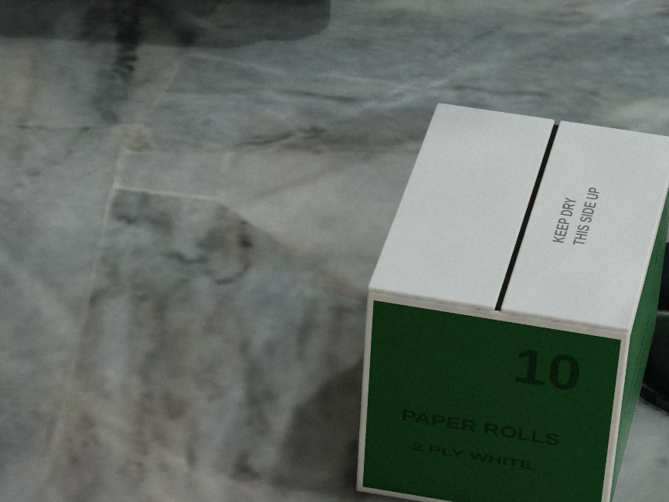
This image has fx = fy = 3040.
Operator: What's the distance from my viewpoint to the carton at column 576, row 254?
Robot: 2.25 m
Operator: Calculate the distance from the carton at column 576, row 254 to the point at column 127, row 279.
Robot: 0.47 m
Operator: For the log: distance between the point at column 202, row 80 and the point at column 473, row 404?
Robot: 0.70 m
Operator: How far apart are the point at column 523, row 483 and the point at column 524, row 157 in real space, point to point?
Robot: 0.26 m
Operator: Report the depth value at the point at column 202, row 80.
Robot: 2.86 m
